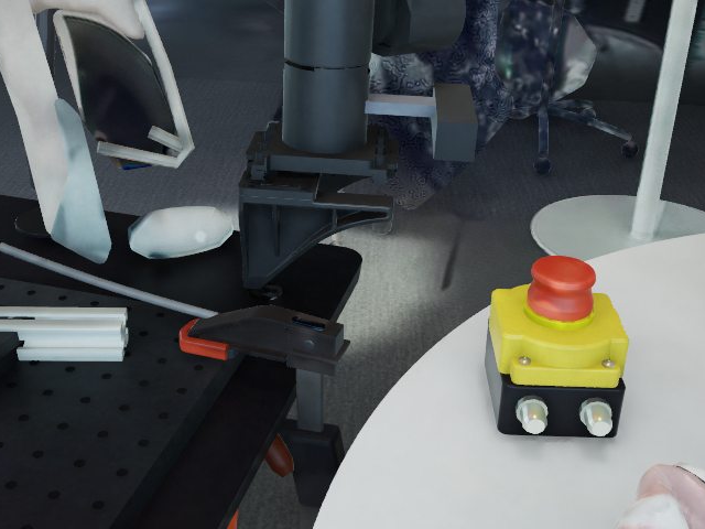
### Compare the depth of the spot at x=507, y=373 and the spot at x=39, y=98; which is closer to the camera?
spot at x=507, y=373

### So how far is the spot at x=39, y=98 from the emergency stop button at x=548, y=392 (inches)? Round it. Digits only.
15

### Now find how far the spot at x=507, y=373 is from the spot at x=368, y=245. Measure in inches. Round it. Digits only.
84

